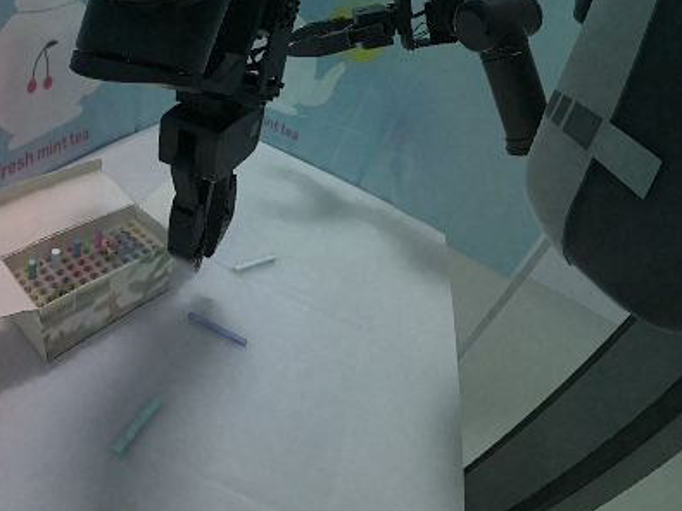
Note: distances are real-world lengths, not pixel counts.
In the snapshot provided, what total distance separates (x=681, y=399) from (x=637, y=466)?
0.11 metres

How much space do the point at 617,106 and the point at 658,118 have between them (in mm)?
34

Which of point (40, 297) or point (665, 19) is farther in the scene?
point (40, 297)

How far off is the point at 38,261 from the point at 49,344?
0.09 m

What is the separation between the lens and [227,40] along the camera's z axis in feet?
0.80

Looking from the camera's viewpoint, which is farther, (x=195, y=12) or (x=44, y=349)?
(x=44, y=349)

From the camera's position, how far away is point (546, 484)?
0.42 metres

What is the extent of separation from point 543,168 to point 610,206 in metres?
0.08

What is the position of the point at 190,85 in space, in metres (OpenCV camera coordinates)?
(-0.078, -0.089, 0.205)

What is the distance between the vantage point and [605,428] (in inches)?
15.03

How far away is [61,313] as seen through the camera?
0.33m

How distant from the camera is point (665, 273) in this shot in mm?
199

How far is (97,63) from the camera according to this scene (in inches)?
6.71

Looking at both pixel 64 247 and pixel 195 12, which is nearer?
pixel 195 12

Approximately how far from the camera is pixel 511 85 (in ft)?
1.71

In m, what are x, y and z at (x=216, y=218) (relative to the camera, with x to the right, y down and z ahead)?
(-0.122, -0.037, 0.412)

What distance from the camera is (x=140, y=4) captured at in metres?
0.15
